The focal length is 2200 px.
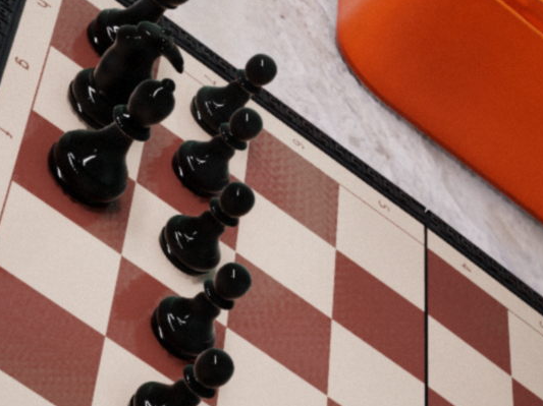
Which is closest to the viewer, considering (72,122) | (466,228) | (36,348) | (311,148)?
(36,348)

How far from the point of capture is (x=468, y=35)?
0.684m

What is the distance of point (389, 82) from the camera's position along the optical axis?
696 mm

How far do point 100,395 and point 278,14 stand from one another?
0.253 m

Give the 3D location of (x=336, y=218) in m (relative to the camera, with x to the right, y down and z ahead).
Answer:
(0.017, 0.004, 0.589)

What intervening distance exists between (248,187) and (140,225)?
0.091 feet

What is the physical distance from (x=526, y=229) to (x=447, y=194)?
38mm

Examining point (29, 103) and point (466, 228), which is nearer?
point (29, 103)

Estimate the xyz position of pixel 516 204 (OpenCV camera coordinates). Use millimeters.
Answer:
(80, 0, 722)

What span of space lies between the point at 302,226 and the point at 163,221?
0.056m

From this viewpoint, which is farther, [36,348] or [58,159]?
[58,159]

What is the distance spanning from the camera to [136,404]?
0.464 meters

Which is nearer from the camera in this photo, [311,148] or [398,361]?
[398,361]

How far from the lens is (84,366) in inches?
18.41

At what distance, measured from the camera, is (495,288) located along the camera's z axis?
24.68 inches

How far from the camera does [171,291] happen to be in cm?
51.0

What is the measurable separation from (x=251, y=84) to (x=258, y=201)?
0.100 feet

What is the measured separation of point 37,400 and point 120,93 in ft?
0.351

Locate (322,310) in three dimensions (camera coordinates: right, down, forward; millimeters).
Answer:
(13, 27, 551)

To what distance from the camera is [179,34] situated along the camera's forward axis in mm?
597

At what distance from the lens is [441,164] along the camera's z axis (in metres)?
0.703

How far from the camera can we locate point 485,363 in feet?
1.942

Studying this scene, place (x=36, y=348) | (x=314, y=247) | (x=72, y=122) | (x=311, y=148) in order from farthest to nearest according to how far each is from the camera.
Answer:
(x=311, y=148)
(x=314, y=247)
(x=72, y=122)
(x=36, y=348)
